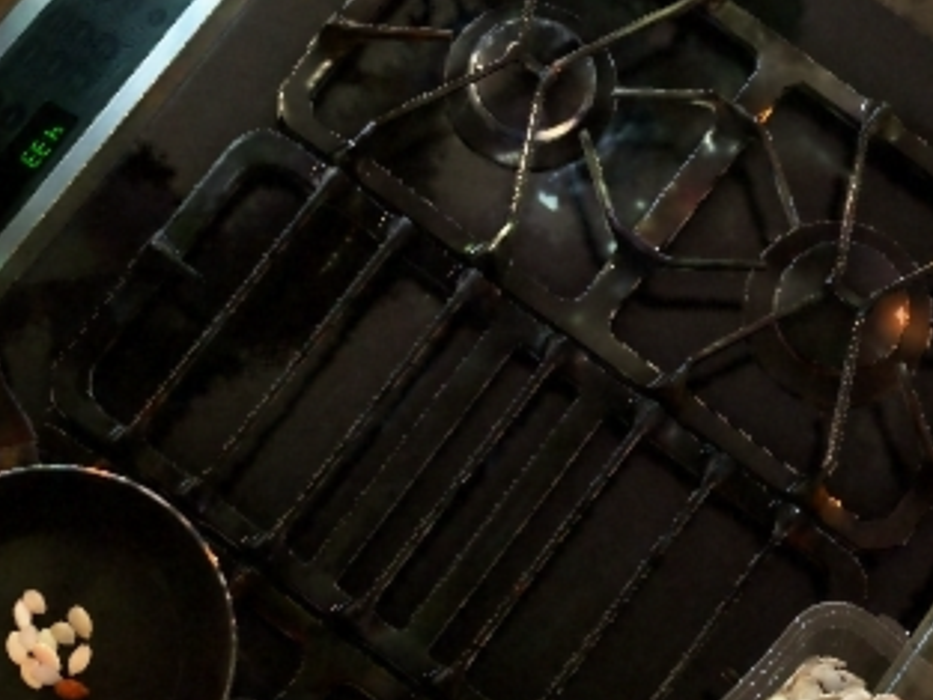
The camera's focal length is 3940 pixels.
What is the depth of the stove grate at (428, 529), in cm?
224.1
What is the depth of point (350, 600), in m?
2.235
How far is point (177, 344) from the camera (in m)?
2.293
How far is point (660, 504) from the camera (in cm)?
229.9
